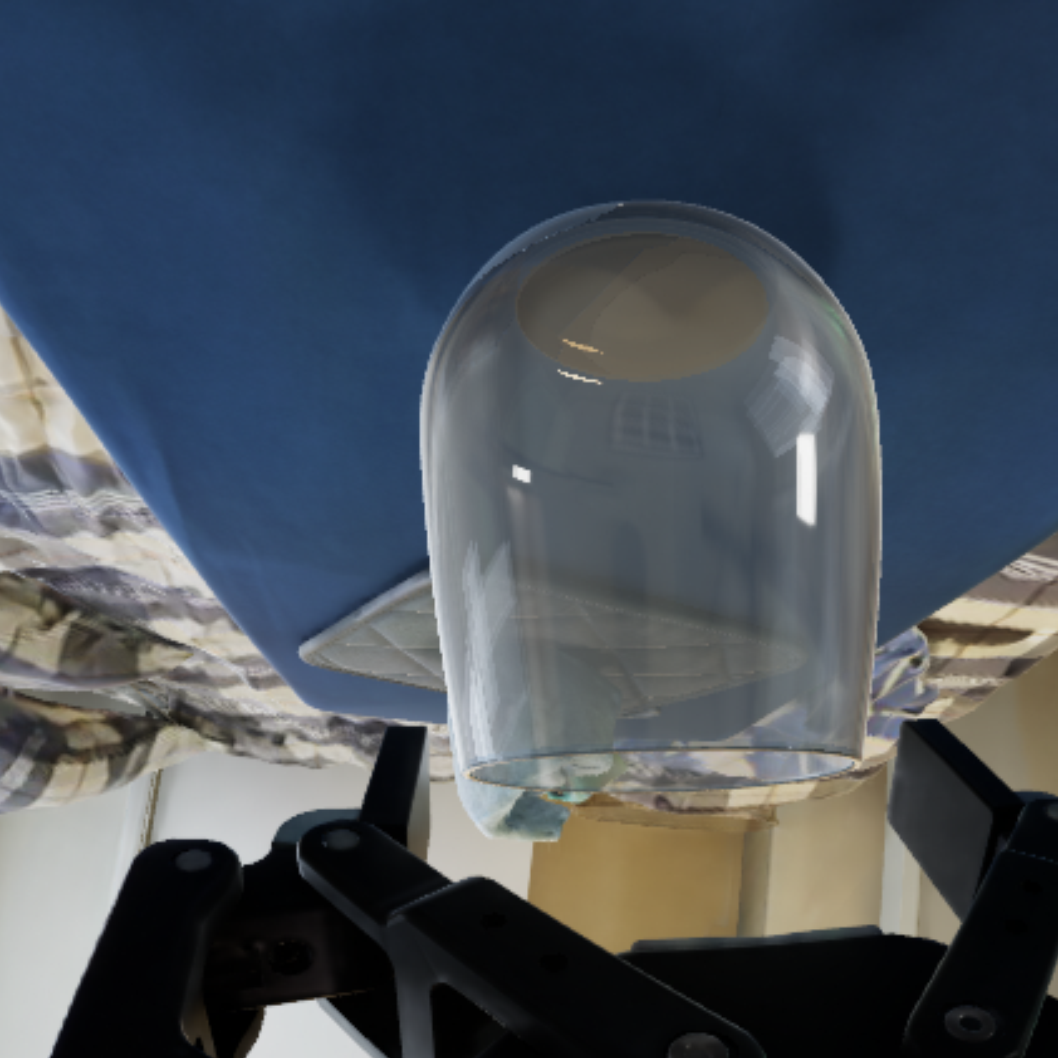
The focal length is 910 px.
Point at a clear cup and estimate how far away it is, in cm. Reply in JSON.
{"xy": [632, 496], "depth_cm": 13.0}
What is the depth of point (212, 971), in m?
0.104
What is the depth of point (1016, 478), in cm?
25.1
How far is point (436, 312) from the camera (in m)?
0.203
